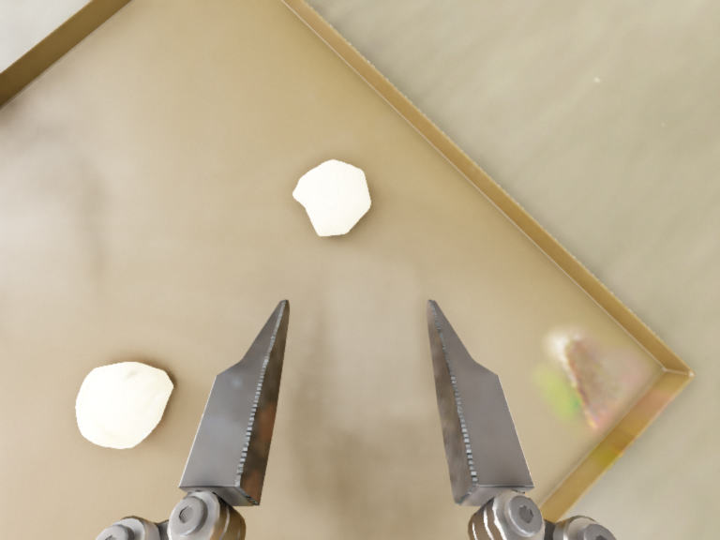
How much farther into the scene does pixel (x=31, y=153) lie than the cream rounded chunk seen at (x=332, y=184) in inches?
=> Roughly 1.3 inches
Can you tell how far pixel (x=354, y=312) is from the camera in inches?
=> Roughly 7.2 inches
Let me check the distance from the cream rounded chunk seen at (x=332, y=184) to pixel (x=354, y=312). [inches]
=> Roughly 2.8 inches
